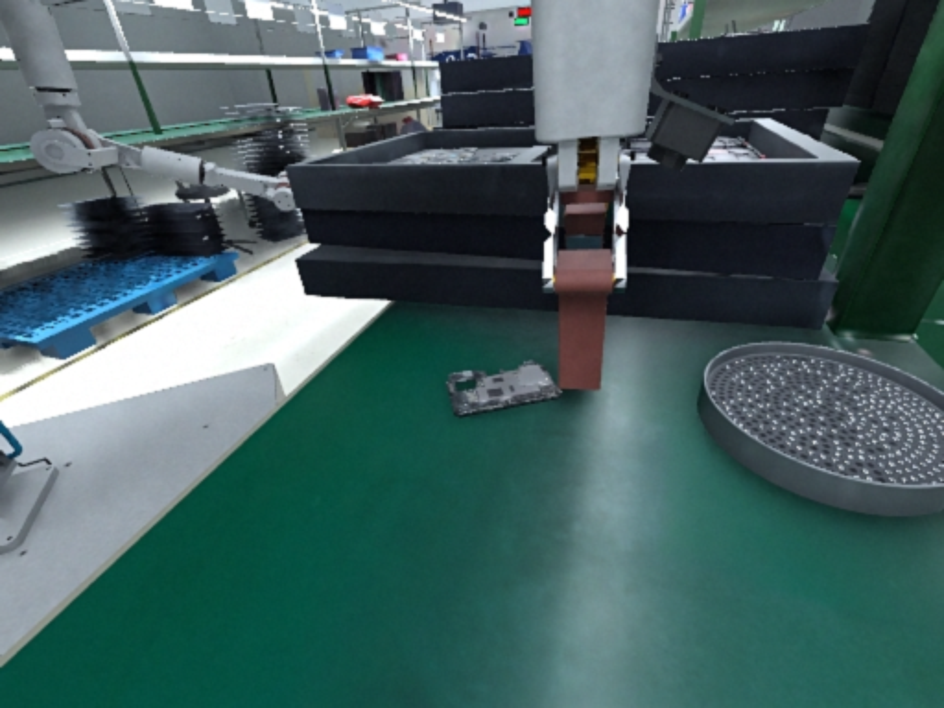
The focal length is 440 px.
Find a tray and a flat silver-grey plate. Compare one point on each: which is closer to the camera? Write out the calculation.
Tray: at (729, 240), depth ≈ 31.0 cm
Flat silver-grey plate: at (491, 391), depth ≈ 27.6 cm
Depths: 27.6 < 31.0
Closer to the camera: flat silver-grey plate
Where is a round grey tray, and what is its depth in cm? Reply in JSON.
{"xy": [852, 460], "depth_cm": 20.1}
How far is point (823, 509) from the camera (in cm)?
19.4
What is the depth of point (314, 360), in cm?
177.9
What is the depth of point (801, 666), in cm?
14.4
